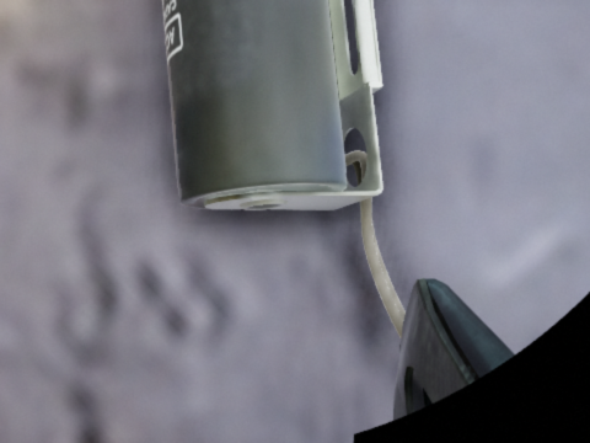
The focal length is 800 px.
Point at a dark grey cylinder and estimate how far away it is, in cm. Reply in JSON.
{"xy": [291, 117], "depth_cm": 15.0}
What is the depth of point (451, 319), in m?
0.103
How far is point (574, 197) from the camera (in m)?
0.178
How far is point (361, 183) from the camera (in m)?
0.168
